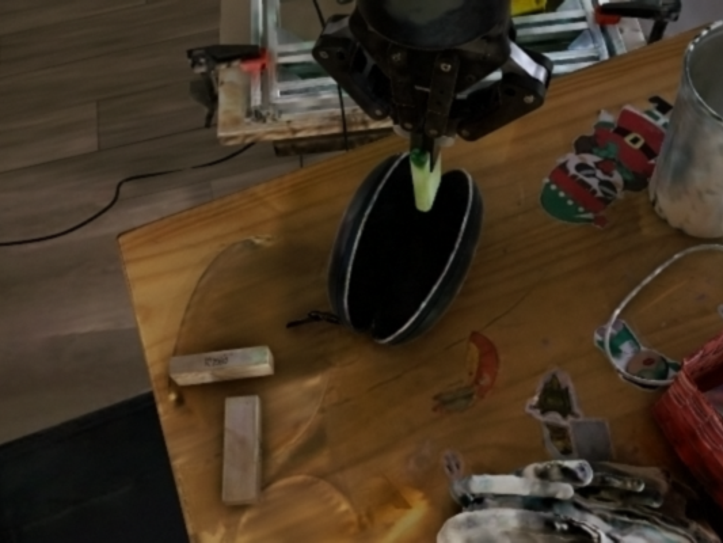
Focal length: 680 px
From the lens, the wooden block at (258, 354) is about 0.51 metres away.
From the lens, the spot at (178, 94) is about 1.93 metres away.
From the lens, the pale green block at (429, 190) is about 0.45 metres away.
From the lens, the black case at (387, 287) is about 0.55 metres away.
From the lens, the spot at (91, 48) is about 2.04 metres away.
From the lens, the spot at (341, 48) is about 0.36 metres away.
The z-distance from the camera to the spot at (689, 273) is 0.54 metres.
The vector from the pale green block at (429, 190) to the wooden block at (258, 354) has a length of 0.18 metres.
